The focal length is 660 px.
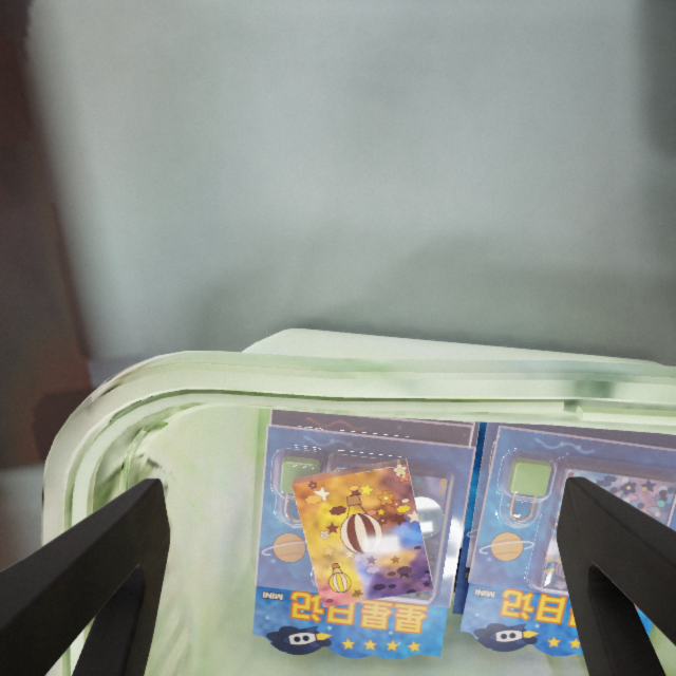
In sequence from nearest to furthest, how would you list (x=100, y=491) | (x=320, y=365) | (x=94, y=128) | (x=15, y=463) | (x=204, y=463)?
(x=320, y=365) → (x=100, y=491) → (x=204, y=463) → (x=94, y=128) → (x=15, y=463)

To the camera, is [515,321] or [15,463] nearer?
[515,321]

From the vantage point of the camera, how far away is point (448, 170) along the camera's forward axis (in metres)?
0.351

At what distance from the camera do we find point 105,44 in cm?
34.3

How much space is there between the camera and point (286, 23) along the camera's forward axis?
33.7 centimetres

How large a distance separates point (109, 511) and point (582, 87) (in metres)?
0.329

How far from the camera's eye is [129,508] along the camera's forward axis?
0.097 m

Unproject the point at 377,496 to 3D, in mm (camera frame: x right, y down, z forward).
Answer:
(18, 71, 296)

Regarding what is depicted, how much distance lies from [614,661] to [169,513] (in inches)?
7.68

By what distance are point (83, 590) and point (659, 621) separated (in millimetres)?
71

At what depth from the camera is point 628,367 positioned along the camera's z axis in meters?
0.191

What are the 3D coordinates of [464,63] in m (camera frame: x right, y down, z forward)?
(0.065, -0.141, 0.338)

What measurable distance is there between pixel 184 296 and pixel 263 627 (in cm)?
18.2

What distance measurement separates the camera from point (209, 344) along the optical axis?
0.380 meters

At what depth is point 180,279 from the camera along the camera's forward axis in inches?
14.61

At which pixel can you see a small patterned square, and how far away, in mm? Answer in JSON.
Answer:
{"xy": [365, 546], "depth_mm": 302}

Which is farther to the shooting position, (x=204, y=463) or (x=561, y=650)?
(x=561, y=650)

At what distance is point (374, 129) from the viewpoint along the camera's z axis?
0.348 m
